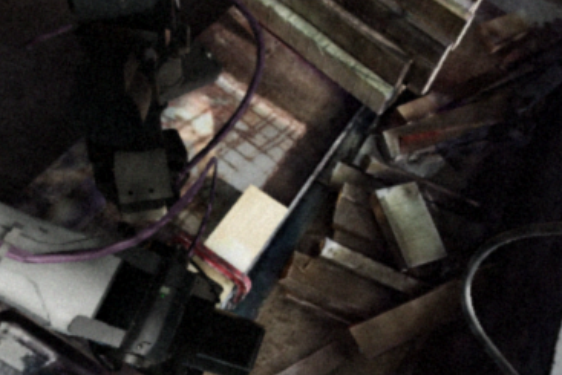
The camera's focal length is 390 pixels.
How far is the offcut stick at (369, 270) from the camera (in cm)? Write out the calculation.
Real span ≈ 16.3 cm
Endpoints: (320, 246), (419, 295)
Span in the image = sqrt((419 - 320)^2 + (295 - 246)^2) = 110 px
Distance = focal length * real span / span in the image = 390 * 16.3 / 110 = 57.8 cm
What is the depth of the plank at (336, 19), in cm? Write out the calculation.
Real span ≈ 5.8 cm
Endpoints: (324, 36), (344, 10)
Span in the image = sqrt((344 - 324)^2 + (36 - 10)^2) = 33 px
Distance = focal length * real span / span in the image = 390 * 5.8 / 33 = 68.5 cm
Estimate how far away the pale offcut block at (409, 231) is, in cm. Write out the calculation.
Real span ≈ 13.3 cm
Endpoints: (390, 186), (424, 264)
Span in the image = sqrt((424 - 390)^2 + (264 - 186)^2) = 85 px
Distance = focal length * real span / span in the image = 390 * 13.3 / 85 = 61.0 cm
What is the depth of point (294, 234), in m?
0.637
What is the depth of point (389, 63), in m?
0.658
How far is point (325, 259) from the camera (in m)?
0.576
